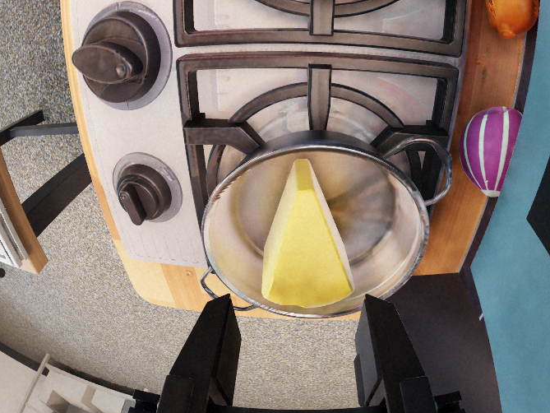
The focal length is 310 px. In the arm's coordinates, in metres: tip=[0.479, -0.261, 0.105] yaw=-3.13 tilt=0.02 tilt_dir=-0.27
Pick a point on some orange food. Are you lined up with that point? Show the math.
Orange food: pixel (510, 5)
Spot straight below the gripper: (298, 292)
Gap right in the image ≈ 0.097 m
Gap up in the image ≈ 0.116 m
Image right, in the arm's axes = (cos(yaw), sin(yaw)) = (cos(-3.13), sin(-3.13)) = (-1.000, -0.012)
Image up, in the arm's axes = (-sin(yaw), cos(yaw)) = (0.012, -1.000)
Move = gap right × image right + gap up × image up = 0.097 × (-1.000, -0.012) + 0.116 × (0.012, -1.000) = (-0.096, -0.117) m
Target = tip + move = (0.479, -0.261) + (-0.096, -0.117) = (0.383, -0.378) m
Distance to move = √((-0.096)² + (-0.117)²) = 0.151 m
Lined up (within 0.02 m)? 0.151 ≥ 0.02, so no
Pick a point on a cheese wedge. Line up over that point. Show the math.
Cheese wedge: pixel (294, 242)
Spot straight below the gripper: (298, 292)
Gap right in the image ≈ -0.002 m
Gap up in the image ≈ 0.020 m
Image right, in the arm's axes = (cos(yaw), sin(yaw)) = (cos(-3.13), sin(-3.13)) = (-1.000, -0.012)
Image up, in the arm's axes = (-sin(yaw), cos(yaw)) = (0.012, -1.000)
Move = gap right × image right + gap up × image up = -0.002 × (-1.000, -0.012) + 0.020 × (0.012, -1.000) = (0.002, -0.020) m
Target = tip + move = (0.479, -0.261) + (0.002, -0.020) = (0.481, -0.281) m
Distance to move = √(0.002² + (-0.020)²) = 0.02010 m
Already lined up (within 0.02 m)? 0.02010 ≥ 0.02, so no
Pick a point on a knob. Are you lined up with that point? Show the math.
Knob: pixel (140, 198)
Spot straight below the gripper: (298, 292)
Gap right in the image ≈ -0.090 m
Gap up in the image ≈ 0.010 m
Image right, in the arm's axes = (cos(yaw), sin(yaw)) = (cos(-3.13), sin(-3.13)) = (-1.000, -0.012)
Image up, in the arm's axes = (-sin(yaw), cos(yaw)) = (0.012, -1.000)
Move = gap right × image right + gap up × image up = -0.090 × (-1.000, -0.012) + 0.010 × (0.012, -1.000) = (0.090, -0.009) m
Target = tip + move = (0.479, -0.261) + (0.090, -0.009) = (0.569, -0.270) m
Distance to move = √(0.090² + (-0.009)²) = 0.090 m
Lined up (within 0.02 m)? 0.090 ≥ 0.02, so no
